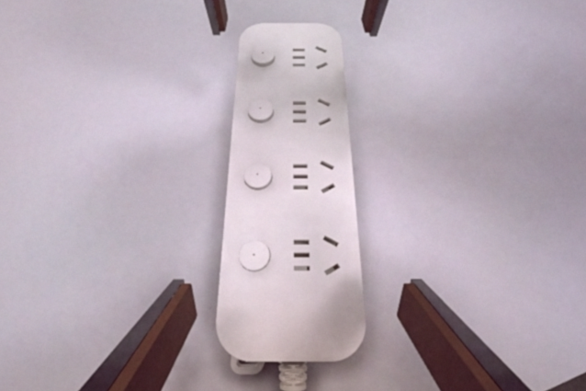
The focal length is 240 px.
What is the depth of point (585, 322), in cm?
13.6
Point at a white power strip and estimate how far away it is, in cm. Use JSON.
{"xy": [264, 286], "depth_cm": 11.2}
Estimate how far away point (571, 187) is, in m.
0.162
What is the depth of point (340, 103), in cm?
14.2
